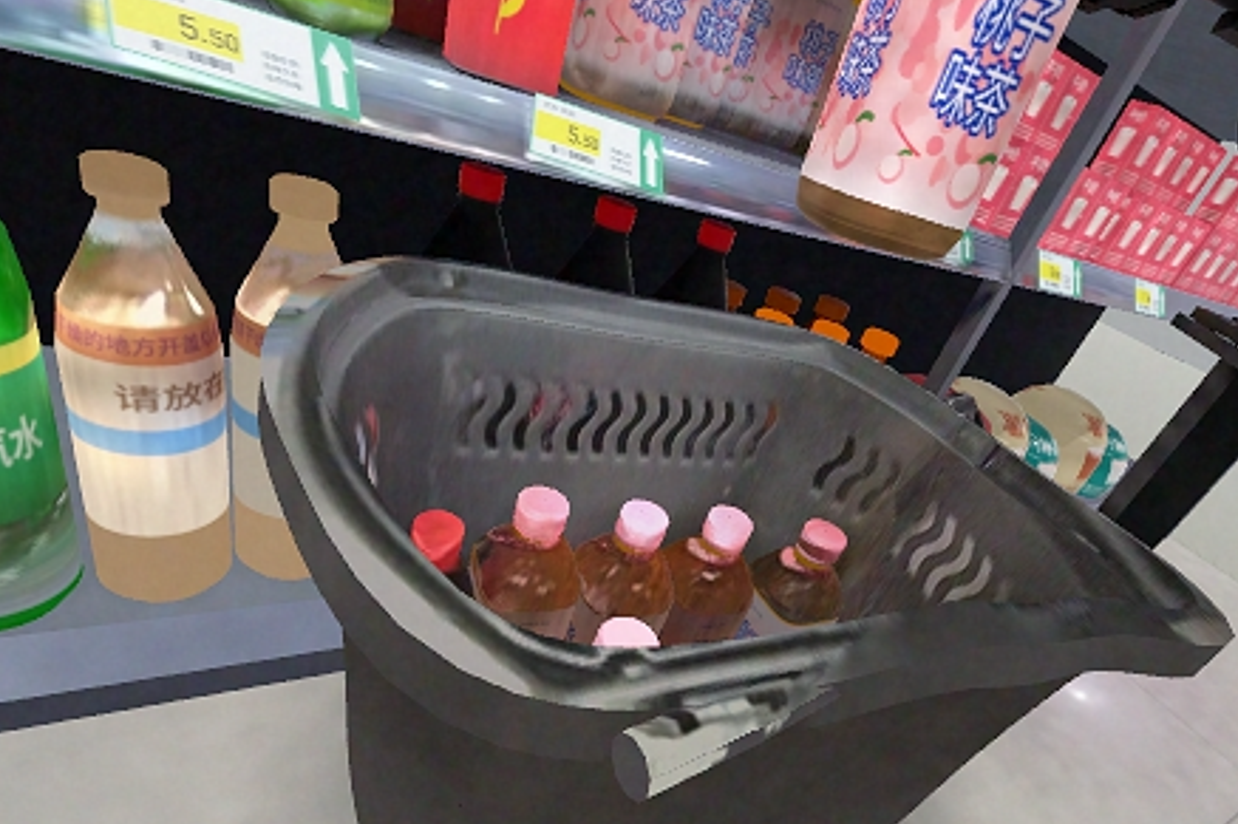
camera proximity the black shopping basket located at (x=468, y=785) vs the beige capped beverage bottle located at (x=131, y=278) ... the black shopping basket
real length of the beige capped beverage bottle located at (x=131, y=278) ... 29.2 centimetres
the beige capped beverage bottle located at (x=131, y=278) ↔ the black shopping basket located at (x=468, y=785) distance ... 34.0 centimetres
